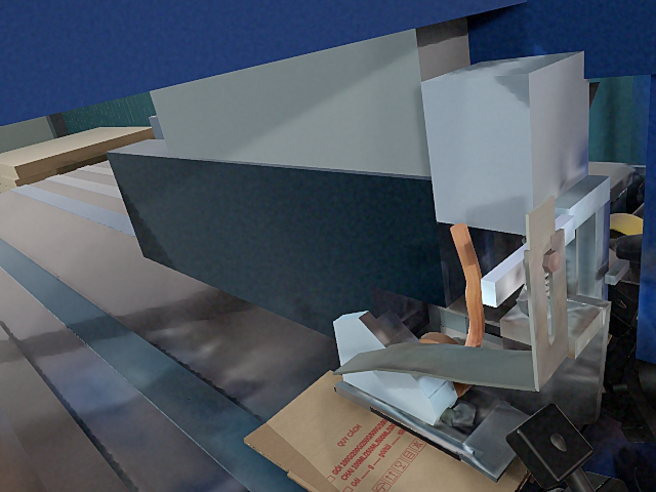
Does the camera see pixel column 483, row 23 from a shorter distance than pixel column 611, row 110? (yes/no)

yes

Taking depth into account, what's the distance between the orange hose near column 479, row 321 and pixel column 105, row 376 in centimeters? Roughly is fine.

65

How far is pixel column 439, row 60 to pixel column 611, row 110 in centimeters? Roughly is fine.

168

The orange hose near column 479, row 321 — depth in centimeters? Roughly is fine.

43

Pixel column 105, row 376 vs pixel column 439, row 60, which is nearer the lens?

pixel column 439, row 60

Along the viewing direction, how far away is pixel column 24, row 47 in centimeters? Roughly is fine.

17

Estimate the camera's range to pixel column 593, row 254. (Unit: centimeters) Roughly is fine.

42

